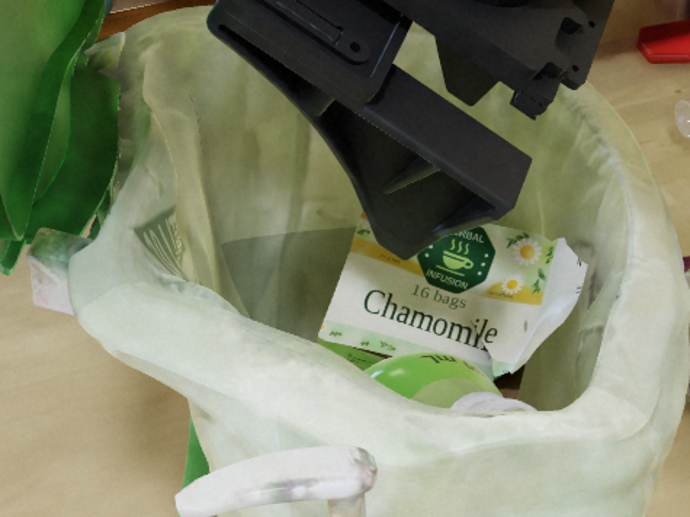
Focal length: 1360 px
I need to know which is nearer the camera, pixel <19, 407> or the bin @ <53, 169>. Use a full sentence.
Comparing pixel <19, 407> and the bin @ <53, 169>, the smaller distance from the camera belongs to the bin @ <53, 169>.
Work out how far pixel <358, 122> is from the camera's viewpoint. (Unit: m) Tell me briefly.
The camera is separated from pixel <358, 122> by 0.404 meters.
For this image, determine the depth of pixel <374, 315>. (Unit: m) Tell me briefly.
The scene depth at pixel <374, 315> is 0.514 meters.
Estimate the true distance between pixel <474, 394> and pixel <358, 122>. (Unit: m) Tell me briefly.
Straight-line distance, pixel <474, 394> to pixel <358, 122>: 0.095 meters.
